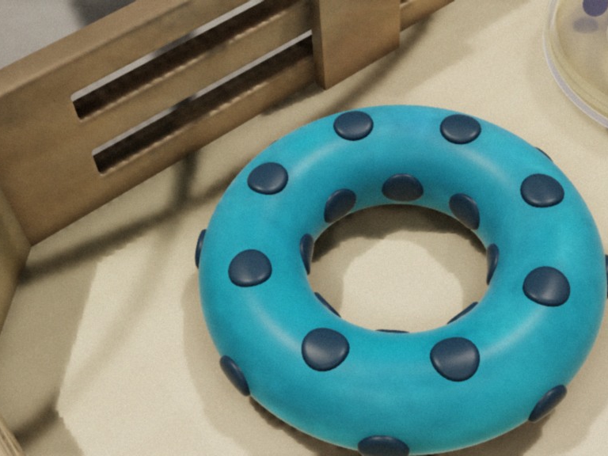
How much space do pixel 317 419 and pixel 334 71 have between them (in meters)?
0.122

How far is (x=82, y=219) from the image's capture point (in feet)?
0.837

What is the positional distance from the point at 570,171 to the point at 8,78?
15.0 cm

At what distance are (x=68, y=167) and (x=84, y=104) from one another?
0.017 metres

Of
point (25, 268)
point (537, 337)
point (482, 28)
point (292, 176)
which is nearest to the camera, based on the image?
point (537, 337)

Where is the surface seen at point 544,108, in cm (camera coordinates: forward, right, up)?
(26.9, 7.1, 3.5)

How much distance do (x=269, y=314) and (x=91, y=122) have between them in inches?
2.97

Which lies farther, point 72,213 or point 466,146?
point 72,213

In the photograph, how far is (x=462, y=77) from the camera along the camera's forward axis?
279 millimetres

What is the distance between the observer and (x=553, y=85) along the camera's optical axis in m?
0.274

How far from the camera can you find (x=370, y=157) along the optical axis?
0.756 feet

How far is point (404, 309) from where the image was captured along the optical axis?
0.230 meters

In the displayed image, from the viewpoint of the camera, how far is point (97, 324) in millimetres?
233

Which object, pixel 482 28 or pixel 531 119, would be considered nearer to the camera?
pixel 531 119

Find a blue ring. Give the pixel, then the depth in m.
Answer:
(258,343), 0.198 m

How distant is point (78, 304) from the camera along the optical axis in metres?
0.238

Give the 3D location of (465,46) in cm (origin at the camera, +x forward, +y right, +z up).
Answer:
(28.8, 5.1, 5.7)

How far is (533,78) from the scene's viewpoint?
0.908ft
